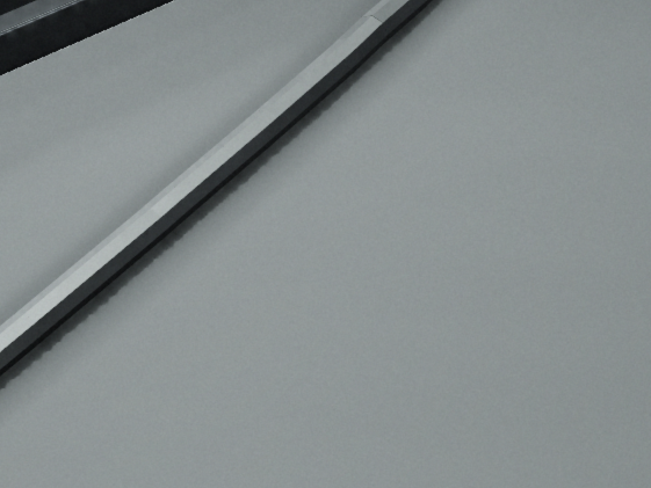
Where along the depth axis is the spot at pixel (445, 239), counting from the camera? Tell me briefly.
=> Close to 64 cm.
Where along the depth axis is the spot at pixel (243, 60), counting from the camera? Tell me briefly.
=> Close to 68 cm.
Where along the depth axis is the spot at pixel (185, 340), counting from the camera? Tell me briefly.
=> Close to 62 cm.
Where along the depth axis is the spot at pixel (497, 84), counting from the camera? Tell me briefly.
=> Close to 68 cm.
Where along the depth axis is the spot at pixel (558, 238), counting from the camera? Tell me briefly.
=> Close to 64 cm.
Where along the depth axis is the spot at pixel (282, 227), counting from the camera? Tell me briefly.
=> Close to 64 cm.
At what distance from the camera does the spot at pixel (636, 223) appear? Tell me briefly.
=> Its depth is about 65 cm.
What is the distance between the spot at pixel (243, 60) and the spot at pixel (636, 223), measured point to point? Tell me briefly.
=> approx 8 cm
